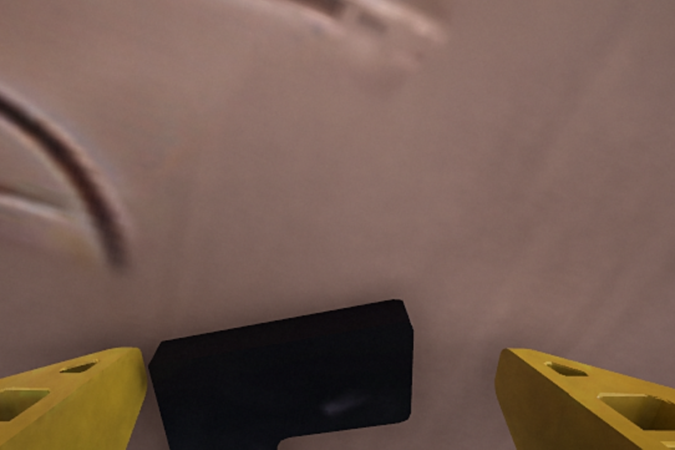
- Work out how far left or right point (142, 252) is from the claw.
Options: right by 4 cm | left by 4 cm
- left by 4 cm
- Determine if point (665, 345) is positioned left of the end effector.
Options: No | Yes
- No
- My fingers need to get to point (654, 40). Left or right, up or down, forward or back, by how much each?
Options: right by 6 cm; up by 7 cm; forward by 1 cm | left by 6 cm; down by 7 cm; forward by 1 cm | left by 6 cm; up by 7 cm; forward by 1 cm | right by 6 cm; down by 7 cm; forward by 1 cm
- right by 6 cm; up by 7 cm; forward by 1 cm
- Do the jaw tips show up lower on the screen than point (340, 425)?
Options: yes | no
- no
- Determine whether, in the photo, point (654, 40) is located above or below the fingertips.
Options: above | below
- above
